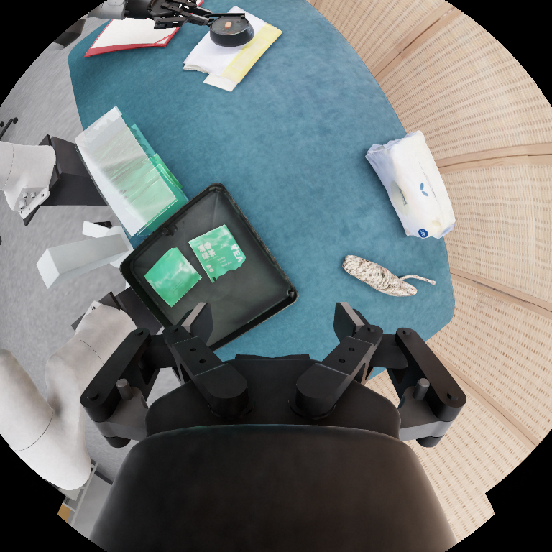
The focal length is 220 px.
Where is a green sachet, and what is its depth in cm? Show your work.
Location: (220, 249)
Edge pixels: (207, 233), (229, 270)
Apparent span = sqrt((229 - 207)**2 + (270 - 233)**2) = 43 px
True span ~ 8.6 cm
Distance = focal length * true span / apparent span = 220 * 8.6 / 43 = 44.0 cm
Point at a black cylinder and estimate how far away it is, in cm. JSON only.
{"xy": [241, 31], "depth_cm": 23.8}
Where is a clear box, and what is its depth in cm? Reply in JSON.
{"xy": [135, 209], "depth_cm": 29.6}
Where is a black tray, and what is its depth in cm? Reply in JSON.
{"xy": [246, 293], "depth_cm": 45.3}
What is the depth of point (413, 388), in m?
0.069
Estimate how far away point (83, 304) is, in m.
1.109
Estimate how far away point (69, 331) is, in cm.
114.1
